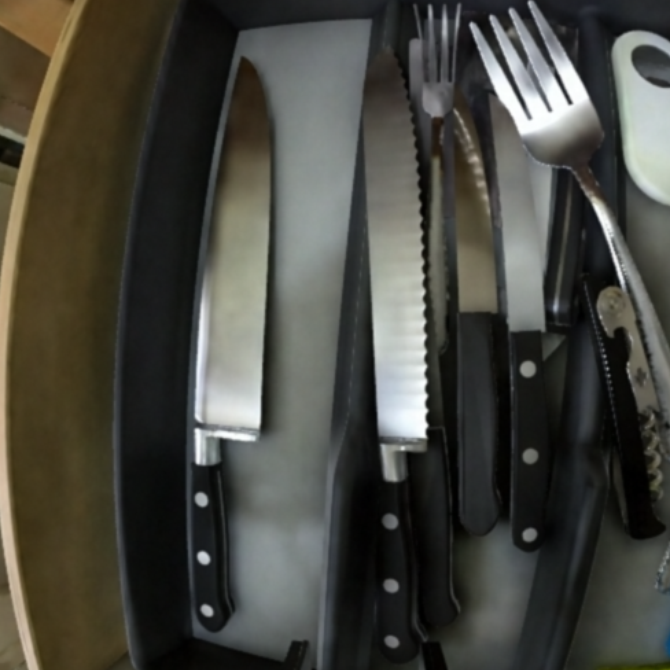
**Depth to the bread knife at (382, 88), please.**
21.5 centimeters

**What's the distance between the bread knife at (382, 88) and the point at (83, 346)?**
19.5 centimeters

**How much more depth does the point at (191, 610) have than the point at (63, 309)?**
3.9 centimeters

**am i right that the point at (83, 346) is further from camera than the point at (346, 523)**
Yes

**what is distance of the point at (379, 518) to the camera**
20.7 centimeters

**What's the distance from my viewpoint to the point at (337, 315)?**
23.5 centimeters

